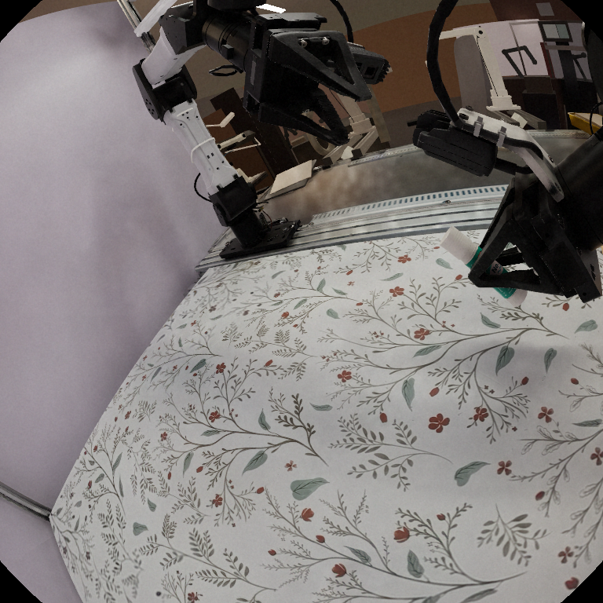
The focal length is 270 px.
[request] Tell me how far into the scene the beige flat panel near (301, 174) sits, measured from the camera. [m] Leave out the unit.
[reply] 0.865
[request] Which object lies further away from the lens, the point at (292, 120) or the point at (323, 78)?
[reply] point at (292, 120)
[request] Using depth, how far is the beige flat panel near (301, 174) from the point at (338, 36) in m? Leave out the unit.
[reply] 0.758
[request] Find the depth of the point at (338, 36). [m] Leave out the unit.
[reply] 0.141
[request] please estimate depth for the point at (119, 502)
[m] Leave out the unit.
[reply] 0.241
